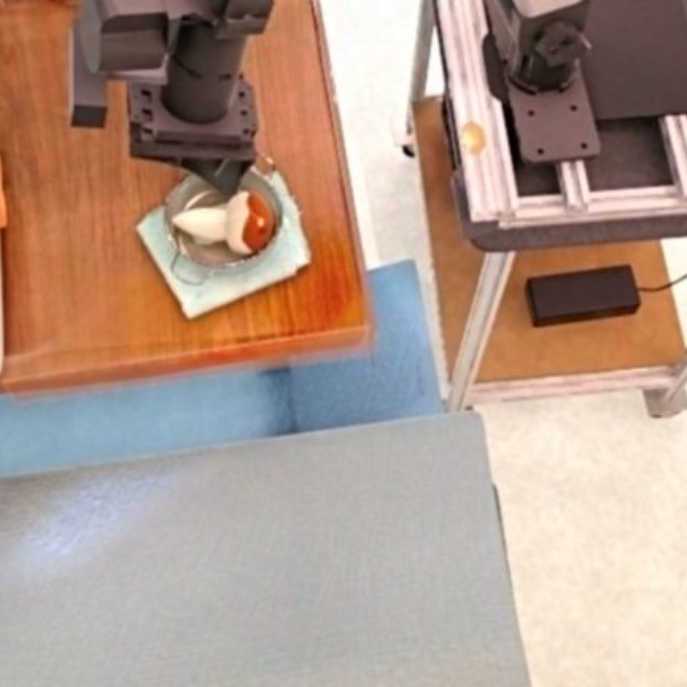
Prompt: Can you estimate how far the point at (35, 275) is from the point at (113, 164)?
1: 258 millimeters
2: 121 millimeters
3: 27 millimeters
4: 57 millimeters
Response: 2

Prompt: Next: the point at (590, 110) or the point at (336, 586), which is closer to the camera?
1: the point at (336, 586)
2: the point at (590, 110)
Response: 1

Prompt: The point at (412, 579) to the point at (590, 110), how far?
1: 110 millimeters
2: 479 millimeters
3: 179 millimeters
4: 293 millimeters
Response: 2

